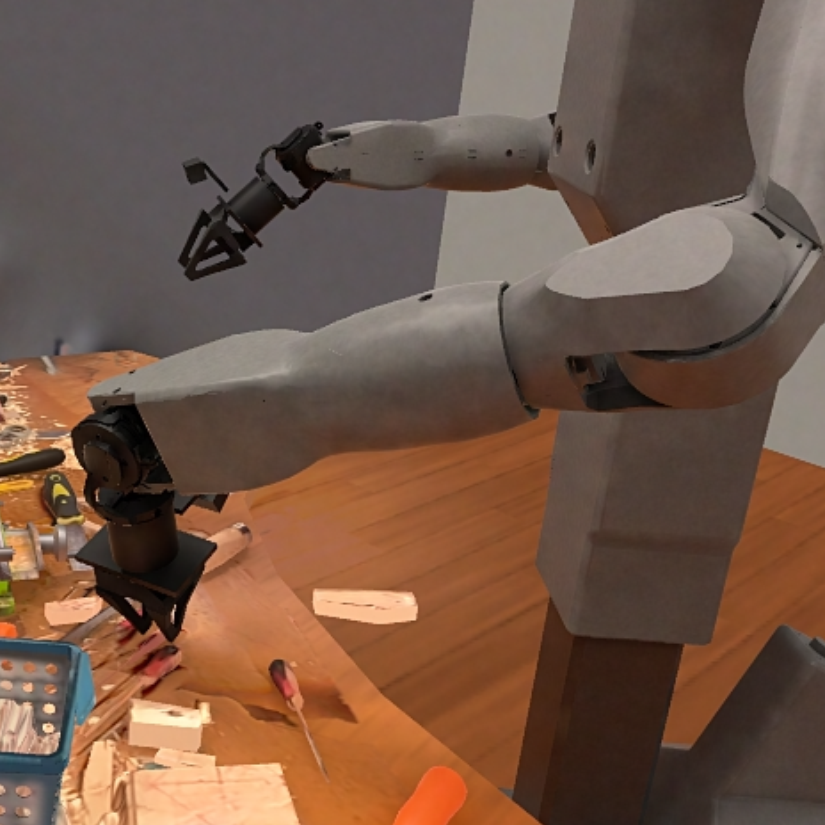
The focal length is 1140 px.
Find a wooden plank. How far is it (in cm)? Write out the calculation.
Position in the image: (253, 808)
Edge pixels: (147, 813), (291, 798)
Size in the image = sqrt((291 - 147)^2 + (813 - 798)^2) = 145 px
Physical size: about 10.4 cm
Distance = focal length * physical size / size in the image = 1140 * 10.4 / 145 = 81.8 cm
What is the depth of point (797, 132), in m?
0.69
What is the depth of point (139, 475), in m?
0.87
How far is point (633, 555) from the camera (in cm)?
118.3
